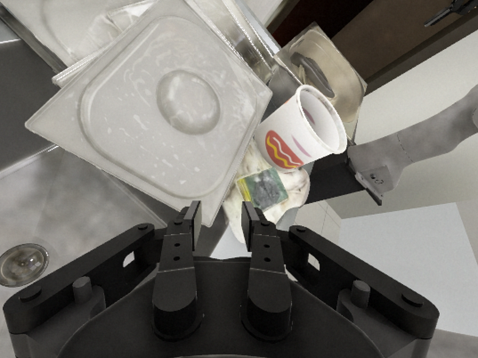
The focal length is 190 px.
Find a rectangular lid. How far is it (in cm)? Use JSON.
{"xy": [134, 127], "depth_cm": 26.5}
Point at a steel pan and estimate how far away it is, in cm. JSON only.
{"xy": [348, 112], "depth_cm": 53.5}
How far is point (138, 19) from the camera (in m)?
0.290
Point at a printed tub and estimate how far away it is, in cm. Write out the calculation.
Pixel: (283, 148)
Edges: (277, 109), (322, 157)
Size in pixels = √((322 - 277)² + (157 - 109)²) = 66 px
Real size ≈ 13.0 cm
Distance = focal length · real size / size in pixels = 190 · 13.0 / 66 = 37.4 cm
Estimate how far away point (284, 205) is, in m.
0.389
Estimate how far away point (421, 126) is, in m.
0.545
